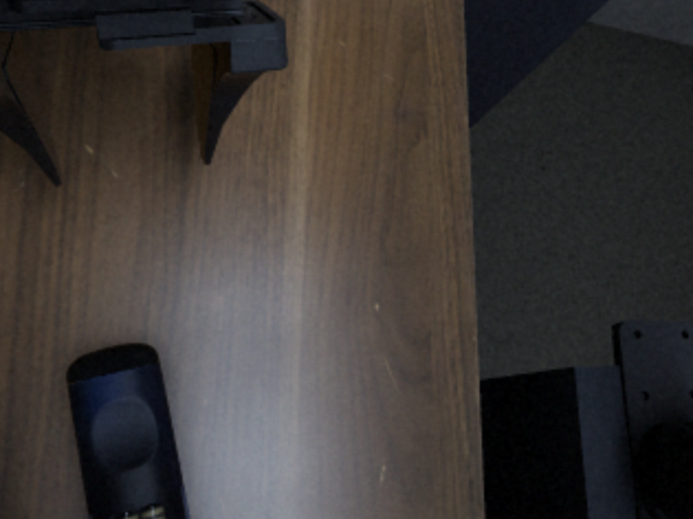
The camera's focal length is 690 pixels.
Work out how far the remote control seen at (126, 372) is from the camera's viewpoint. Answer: 35 centimetres
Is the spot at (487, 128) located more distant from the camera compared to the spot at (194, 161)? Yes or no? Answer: Yes
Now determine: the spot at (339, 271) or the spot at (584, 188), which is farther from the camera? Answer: The spot at (584, 188)
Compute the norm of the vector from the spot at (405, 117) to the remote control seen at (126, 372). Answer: 22 centimetres
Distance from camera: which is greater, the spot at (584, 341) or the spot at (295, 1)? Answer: The spot at (584, 341)
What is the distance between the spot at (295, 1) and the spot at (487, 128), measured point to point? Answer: 110 centimetres
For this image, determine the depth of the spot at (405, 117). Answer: 44 centimetres
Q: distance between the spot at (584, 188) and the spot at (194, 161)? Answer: 127 centimetres
